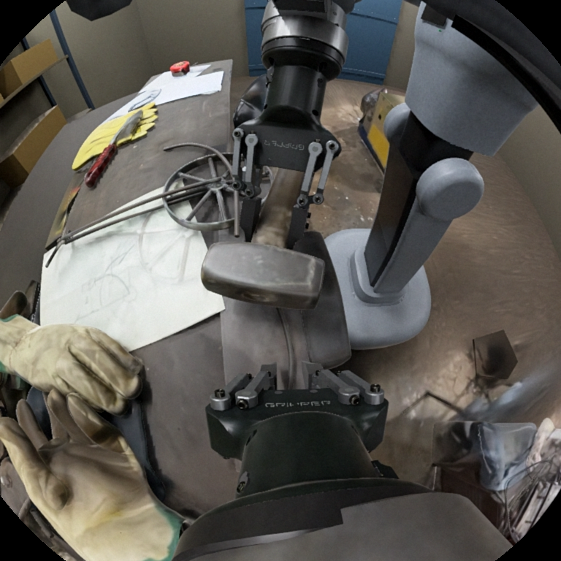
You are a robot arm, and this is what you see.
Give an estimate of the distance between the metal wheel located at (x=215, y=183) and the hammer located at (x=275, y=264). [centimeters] 18.9 cm
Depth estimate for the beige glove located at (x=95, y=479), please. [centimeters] 10.8 cm
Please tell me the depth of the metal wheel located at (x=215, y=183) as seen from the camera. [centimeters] 31.0 cm
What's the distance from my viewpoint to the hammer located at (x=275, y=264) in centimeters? 19.2 cm
